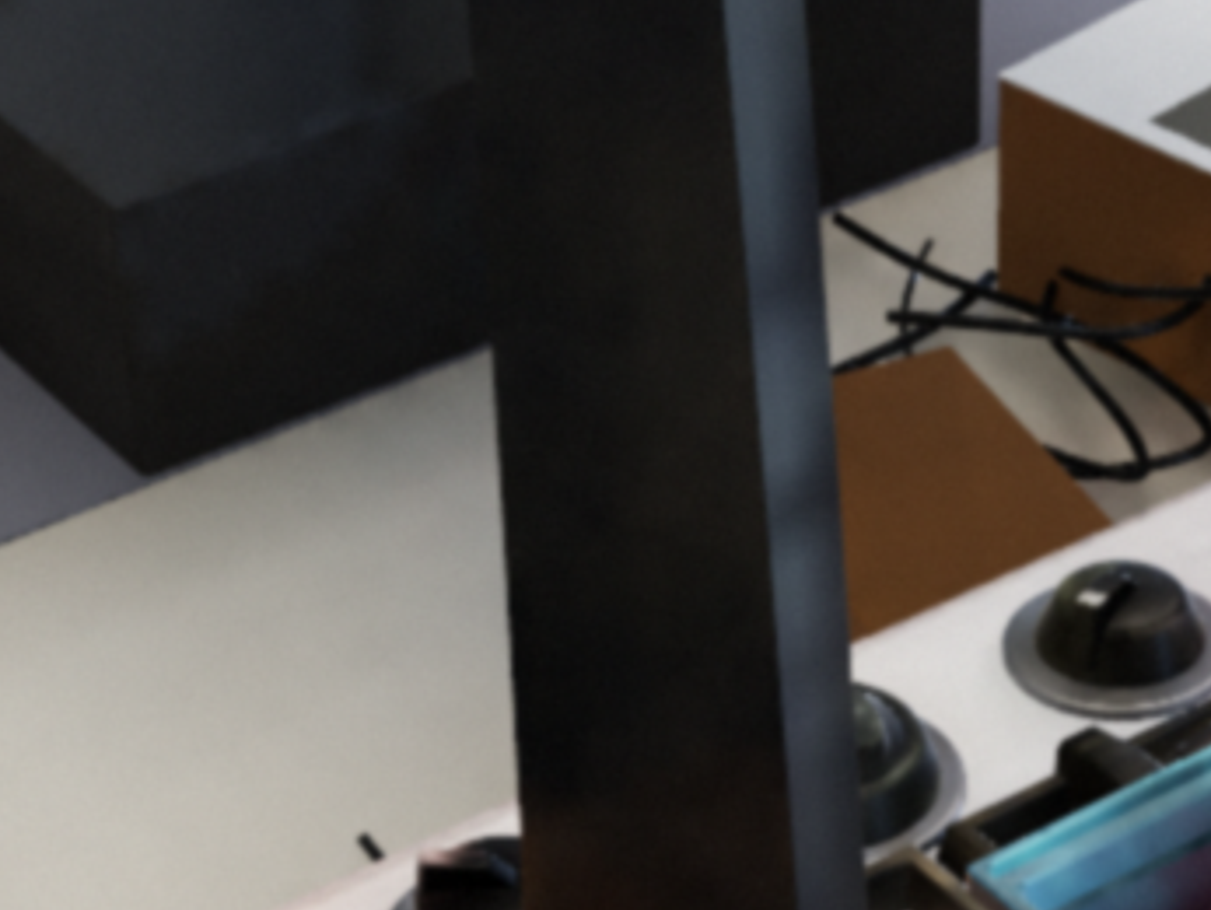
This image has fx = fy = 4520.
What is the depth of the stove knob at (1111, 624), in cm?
94.2
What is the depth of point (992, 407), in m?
1.83
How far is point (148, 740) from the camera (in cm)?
192.6
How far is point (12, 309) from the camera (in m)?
2.15
